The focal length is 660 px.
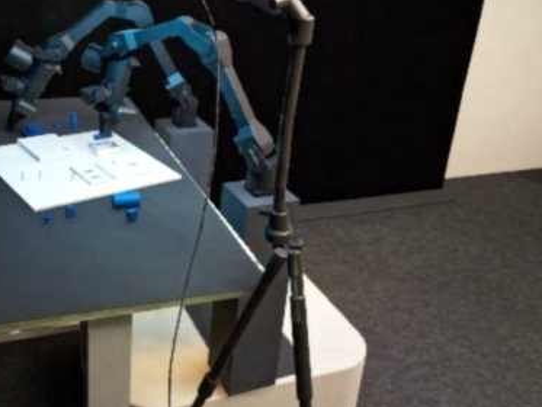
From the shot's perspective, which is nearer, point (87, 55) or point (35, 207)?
point (35, 207)

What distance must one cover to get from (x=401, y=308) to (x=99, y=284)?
184.9 centimetres

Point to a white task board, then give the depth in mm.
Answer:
(29, 169), 1566 mm

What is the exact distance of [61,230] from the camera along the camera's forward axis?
133.0cm

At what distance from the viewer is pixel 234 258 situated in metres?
1.310

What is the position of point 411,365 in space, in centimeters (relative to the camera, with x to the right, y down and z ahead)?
(50.4, 58.2, 246.8)

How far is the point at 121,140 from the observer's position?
180.5cm

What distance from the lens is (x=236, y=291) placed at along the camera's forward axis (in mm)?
1206

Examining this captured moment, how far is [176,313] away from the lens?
207.1 centimetres

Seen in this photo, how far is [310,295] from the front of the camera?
2.251 m

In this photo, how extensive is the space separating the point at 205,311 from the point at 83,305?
1.008 m

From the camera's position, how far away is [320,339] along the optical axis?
2041 mm

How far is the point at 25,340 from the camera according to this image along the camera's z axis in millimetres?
2320

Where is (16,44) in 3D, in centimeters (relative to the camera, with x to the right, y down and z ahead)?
(-67.8, -42.4, 169.8)

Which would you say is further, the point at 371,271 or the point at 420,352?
the point at 371,271

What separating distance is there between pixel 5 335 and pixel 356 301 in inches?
54.70

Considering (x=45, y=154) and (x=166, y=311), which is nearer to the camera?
(x=45, y=154)

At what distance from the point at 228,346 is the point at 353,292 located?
5.415ft
